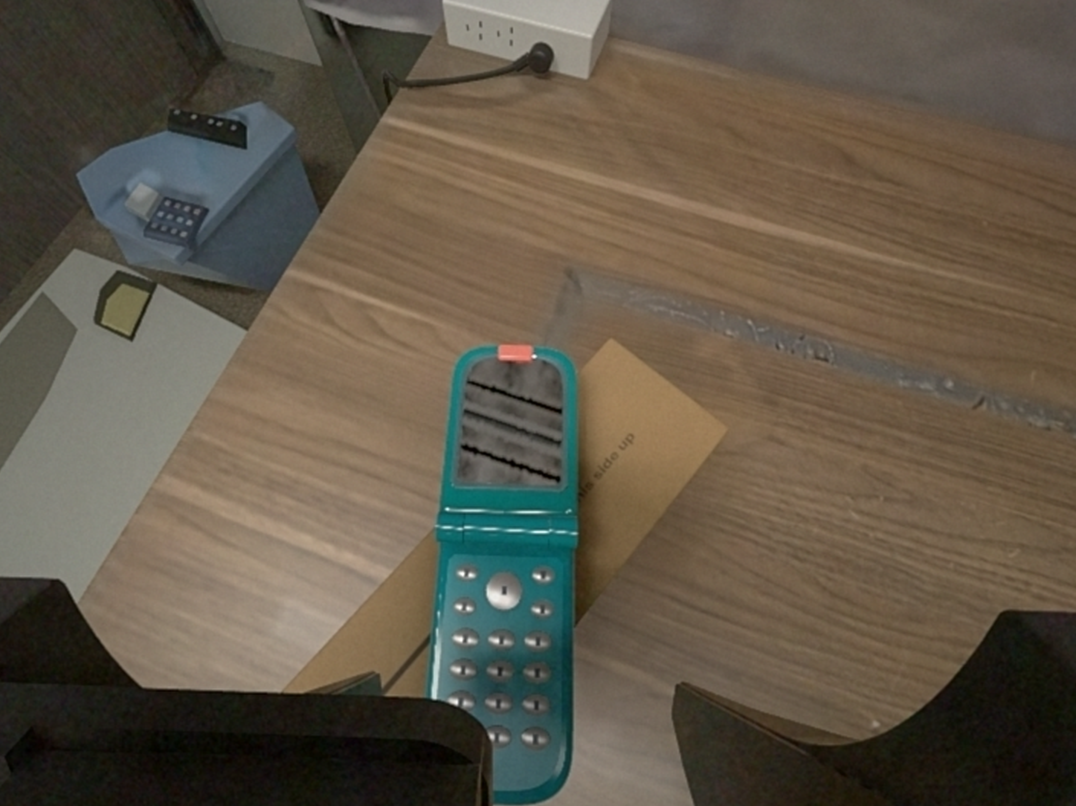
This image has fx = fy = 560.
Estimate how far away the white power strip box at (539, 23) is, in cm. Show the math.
True span ≈ 14.9 cm
Edge pixels: (442, 1), (605, 38)
Span in the image = √((605 − 442)² + (38 − 1)²) = 167 px
Depth = focal length × true span / span in the image = 560 × 14.9 / 167 = 50.0 cm
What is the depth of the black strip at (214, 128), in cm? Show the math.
True span ≈ 17.3 cm
Edge pixels: (168, 117), (247, 136)
Span in the image = √((247 − 168)² + (136 − 117)²) = 81 px
Depth = focal length × true span / span in the image = 560 × 17.3 / 81 = 119.6 cm
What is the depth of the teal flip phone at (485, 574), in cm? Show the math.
True span ≈ 4.9 cm
Edge pixels: (436, 574), (573, 576)
Span in the image = √((573 − 436)² + (576 − 574)²) = 137 px
Depth = focal length × true span / span in the image = 560 × 4.9 / 137 = 20.0 cm
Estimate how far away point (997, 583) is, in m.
0.348
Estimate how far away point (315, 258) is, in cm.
44.3
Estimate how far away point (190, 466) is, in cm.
37.7
